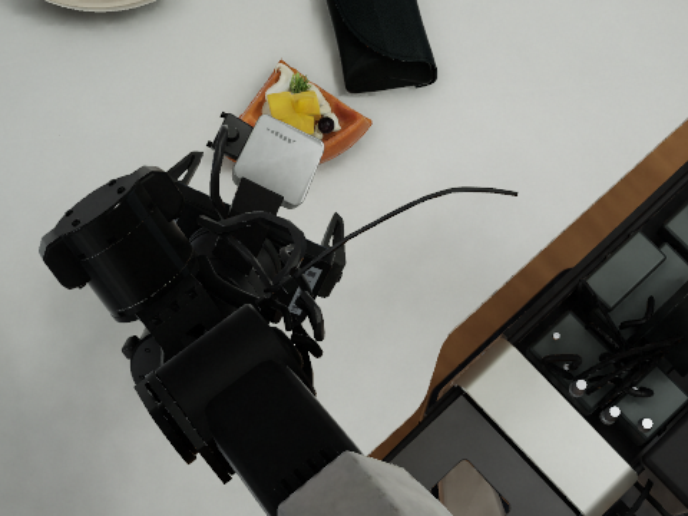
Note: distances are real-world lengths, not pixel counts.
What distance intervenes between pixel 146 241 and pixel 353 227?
0.32m

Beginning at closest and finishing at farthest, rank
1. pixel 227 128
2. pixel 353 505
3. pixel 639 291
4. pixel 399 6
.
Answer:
pixel 353 505 → pixel 227 128 → pixel 399 6 → pixel 639 291

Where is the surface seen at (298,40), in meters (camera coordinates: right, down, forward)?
(-0.035, -0.168, 0.991)

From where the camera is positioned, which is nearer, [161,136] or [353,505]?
[353,505]

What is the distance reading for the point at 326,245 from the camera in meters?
0.81

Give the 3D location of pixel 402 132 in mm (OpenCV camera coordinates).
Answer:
(44, -95, 975)

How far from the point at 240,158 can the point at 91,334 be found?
286 mm

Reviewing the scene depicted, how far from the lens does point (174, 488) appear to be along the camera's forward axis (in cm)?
91.4

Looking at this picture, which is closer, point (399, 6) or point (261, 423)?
point (261, 423)

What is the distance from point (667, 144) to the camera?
5.574 ft

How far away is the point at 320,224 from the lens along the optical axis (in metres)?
0.96

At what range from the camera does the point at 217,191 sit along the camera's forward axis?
69.3 cm

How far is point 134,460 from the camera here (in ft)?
3.01

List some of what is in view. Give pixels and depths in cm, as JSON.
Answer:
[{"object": "black folded pouch", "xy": [394, 58], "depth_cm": 94.6}]

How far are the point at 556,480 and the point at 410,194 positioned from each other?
0.25 m

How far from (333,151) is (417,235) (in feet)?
0.29

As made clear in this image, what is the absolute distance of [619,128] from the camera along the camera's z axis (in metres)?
0.98

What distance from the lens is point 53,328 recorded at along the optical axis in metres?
0.94
